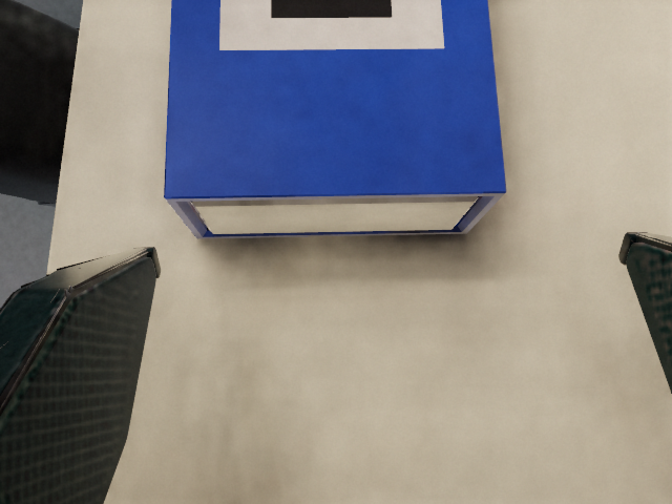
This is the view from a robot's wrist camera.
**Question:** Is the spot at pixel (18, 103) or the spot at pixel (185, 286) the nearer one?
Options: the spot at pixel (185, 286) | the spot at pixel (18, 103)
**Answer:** the spot at pixel (185, 286)

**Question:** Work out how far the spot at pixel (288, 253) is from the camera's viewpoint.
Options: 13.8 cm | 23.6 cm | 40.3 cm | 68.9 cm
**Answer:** 13.8 cm

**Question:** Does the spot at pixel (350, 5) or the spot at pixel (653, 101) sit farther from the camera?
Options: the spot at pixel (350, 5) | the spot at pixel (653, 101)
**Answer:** the spot at pixel (653, 101)

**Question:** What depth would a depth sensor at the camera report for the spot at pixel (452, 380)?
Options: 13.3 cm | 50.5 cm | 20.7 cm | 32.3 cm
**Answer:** 13.3 cm

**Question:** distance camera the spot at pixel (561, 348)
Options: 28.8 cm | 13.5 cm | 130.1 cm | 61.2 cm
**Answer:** 13.5 cm

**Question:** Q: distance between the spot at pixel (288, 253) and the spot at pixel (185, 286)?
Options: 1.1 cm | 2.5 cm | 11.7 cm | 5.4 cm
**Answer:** 2.5 cm

